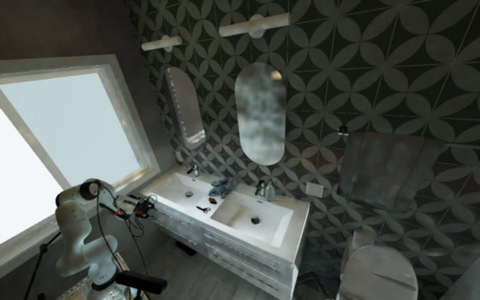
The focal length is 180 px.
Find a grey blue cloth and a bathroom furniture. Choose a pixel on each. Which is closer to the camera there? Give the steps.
Grey blue cloth: at (224, 184), depth ≈ 153.3 cm
Bathroom furniture: at (233, 247), depth ≈ 128.3 cm
Compare the depths: 128.3 < 153.3
Answer: bathroom furniture
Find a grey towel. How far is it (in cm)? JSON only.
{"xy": [400, 157], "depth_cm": 86.4}
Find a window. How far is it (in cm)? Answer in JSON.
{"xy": [75, 130], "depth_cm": 129.4}
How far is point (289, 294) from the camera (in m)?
1.20
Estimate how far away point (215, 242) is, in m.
1.39
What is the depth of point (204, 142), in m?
1.63
